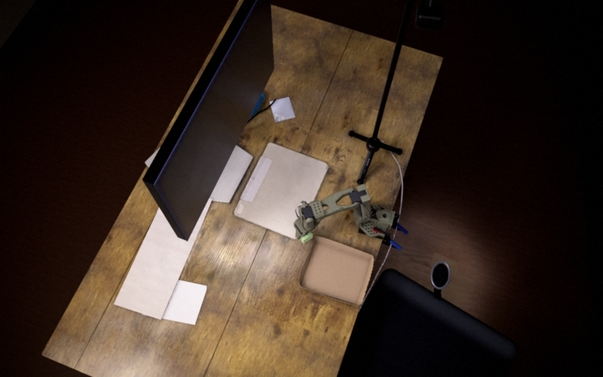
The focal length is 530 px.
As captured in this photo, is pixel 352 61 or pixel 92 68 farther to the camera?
pixel 92 68

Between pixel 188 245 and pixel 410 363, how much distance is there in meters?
0.772

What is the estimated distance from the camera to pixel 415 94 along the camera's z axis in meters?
1.877

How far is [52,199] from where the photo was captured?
234.4cm

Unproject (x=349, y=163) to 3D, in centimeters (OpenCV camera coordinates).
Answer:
(16.0, -8.2, 176.2)

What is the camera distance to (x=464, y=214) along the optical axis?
234.3 cm

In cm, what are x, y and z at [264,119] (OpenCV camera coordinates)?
(-12.8, -23.5, 182.5)

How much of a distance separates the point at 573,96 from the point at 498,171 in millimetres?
589

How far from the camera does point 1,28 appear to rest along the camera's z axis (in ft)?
8.445

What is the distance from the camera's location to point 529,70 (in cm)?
266.0

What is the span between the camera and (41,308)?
2.152 metres

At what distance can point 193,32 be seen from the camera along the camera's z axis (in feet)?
8.942

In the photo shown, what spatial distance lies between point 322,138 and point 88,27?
1626mm

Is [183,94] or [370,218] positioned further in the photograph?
[183,94]

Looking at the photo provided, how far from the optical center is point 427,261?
2253 mm

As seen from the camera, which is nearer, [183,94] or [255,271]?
[255,271]

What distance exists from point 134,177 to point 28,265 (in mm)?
563
